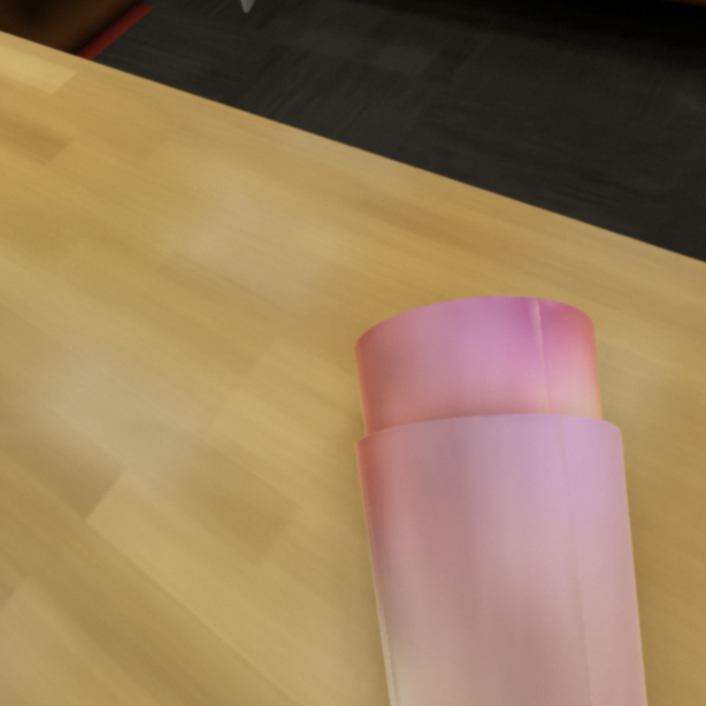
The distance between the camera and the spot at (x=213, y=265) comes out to 9.7 inches.
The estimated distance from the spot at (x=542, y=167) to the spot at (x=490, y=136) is 6.4 inches.
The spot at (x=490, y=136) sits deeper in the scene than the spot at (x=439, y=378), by 44.7 inches.
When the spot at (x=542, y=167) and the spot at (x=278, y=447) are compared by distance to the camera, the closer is the spot at (x=278, y=447).
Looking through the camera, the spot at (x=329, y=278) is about 9.2 inches away.
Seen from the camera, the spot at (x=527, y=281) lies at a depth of 8.7 inches.
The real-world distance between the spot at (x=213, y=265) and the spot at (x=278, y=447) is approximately 4.1 inches.
